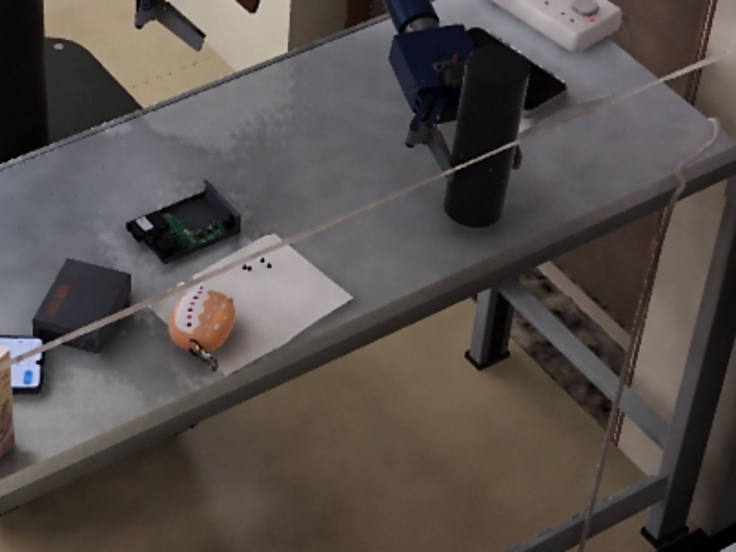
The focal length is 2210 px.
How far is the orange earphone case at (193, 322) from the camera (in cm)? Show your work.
Real size ≈ 6.0 cm
Opposite edges: (171, 315), (227, 335)
Size in pixels = √((227 - 171)² + (335 - 315)²) = 59 px
Distance from the camera = focal length · real size / size in pixels = 2210 · 6.0 / 59 = 224.7 cm
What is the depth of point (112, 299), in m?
2.23
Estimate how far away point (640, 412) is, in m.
2.91
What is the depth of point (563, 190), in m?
2.41
